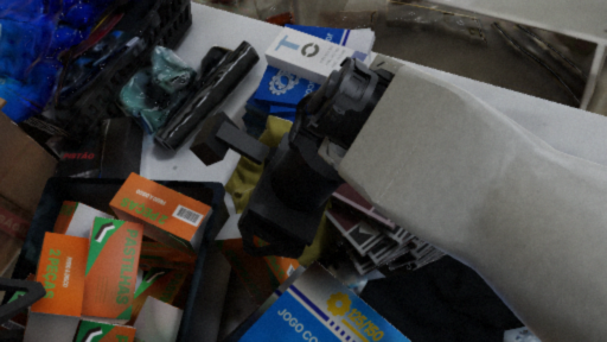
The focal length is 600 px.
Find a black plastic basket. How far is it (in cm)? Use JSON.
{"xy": [173, 30], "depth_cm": 94.2}
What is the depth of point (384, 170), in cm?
37.9
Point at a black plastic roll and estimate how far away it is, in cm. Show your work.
Location: (192, 108)
Endpoints: (161, 142), (245, 41)
Size in the image = √((245 - 161)² + (142 - 41)²) = 131 px
Real size ≈ 19.7 cm
Distance from the camera = focal length × real size / size in the image = 600 × 19.7 / 131 = 90.2 cm
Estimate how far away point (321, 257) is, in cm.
69.6
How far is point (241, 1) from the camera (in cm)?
202.1
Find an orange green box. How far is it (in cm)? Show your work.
Location: (147, 201)
Endpoints: (117, 192), (203, 233)
Size in the image = √((203 - 117)² + (233 - 192)²) = 95 px
Real size ≈ 10.6 cm
Distance from the camera = focal length × real size / size in the image = 600 × 10.6 / 95 = 66.9 cm
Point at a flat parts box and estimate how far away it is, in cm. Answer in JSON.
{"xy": [281, 90], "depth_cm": 74.2}
